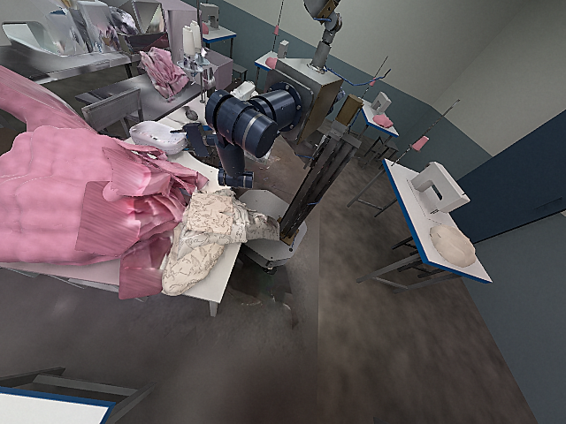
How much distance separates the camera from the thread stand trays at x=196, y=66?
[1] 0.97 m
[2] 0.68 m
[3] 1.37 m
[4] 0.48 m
1
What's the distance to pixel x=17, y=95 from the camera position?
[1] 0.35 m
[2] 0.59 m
2
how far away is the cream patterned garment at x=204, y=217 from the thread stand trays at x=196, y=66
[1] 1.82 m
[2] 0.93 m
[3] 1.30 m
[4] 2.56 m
2
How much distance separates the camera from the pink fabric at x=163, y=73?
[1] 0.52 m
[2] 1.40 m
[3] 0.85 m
2
